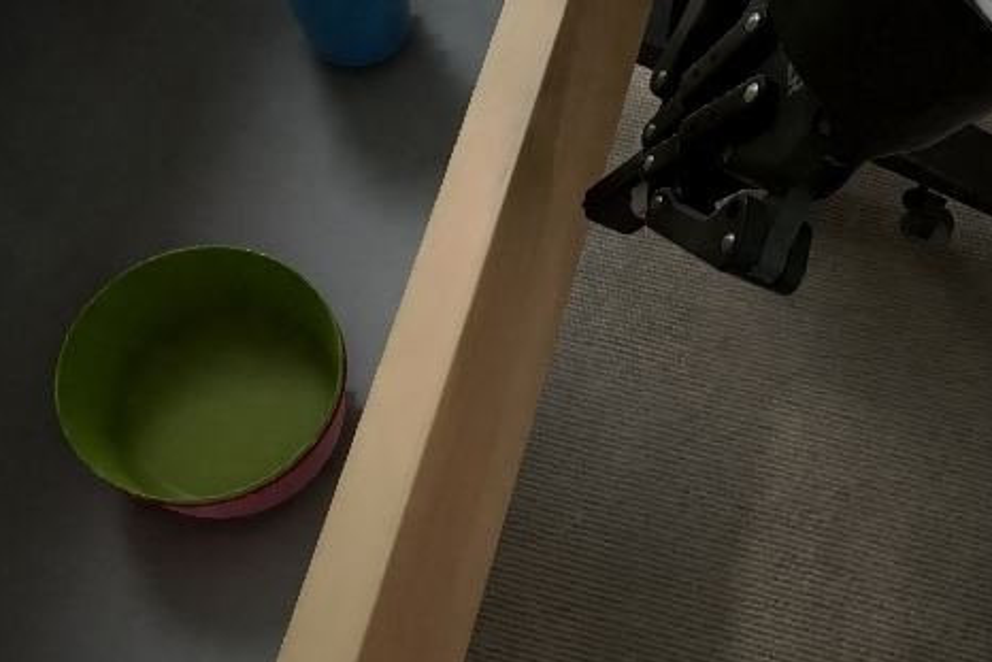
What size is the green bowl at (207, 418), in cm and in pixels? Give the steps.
Real span: about 11.9 cm
Edges: (55, 374), (342, 374)
Span in pixels = 342 - 55 = 287 px
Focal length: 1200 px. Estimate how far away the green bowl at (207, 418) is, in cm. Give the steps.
Depth = focal length * real span / span in pixels = 1200 * 11.9 / 287 = 49.8 cm
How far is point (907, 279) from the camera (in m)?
1.20
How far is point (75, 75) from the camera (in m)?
0.62
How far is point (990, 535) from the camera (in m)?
1.11
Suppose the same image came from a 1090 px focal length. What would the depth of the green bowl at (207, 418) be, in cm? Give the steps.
Depth = focal length * real span / span in pixels = 1090 * 11.9 / 287 = 45.2 cm
